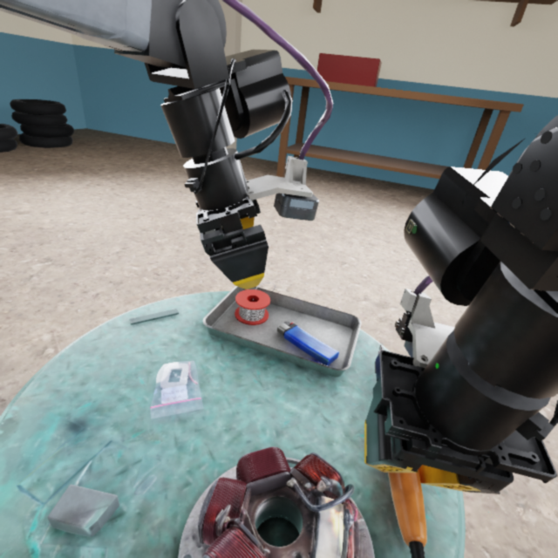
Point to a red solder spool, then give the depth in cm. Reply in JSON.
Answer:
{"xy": [256, 316], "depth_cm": 43.9}

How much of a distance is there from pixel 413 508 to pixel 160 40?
385 millimetres

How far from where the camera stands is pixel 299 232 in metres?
2.00

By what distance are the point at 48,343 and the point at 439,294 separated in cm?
151.8

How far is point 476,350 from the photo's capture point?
6.75 inches

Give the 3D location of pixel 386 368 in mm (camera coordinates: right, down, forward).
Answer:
(77, 64, 240)

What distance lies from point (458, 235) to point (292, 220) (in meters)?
2.01

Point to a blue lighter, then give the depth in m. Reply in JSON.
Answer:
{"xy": [321, 353], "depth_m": 0.388}

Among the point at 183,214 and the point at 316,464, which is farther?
the point at 183,214

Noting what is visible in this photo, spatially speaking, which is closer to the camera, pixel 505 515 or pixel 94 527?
pixel 94 527

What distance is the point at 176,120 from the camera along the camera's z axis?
301 millimetres

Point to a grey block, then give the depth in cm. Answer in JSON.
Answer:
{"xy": [83, 517], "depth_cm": 22.2}

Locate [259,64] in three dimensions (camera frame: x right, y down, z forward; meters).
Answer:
(-0.019, -0.206, 0.323)

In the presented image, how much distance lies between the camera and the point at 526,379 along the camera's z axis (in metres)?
0.16

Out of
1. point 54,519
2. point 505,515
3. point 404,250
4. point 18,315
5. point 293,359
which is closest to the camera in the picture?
point 54,519

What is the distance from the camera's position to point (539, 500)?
0.75 m

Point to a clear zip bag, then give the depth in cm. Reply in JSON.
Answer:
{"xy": [173, 396], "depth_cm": 32.7}

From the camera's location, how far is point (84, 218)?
183.9 centimetres

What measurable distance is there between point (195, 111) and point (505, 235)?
0.859 feet

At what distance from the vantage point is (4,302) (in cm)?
115.1

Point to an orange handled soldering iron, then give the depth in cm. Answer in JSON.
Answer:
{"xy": [406, 487], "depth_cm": 25.4}

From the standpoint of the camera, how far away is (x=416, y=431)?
0.661 feet
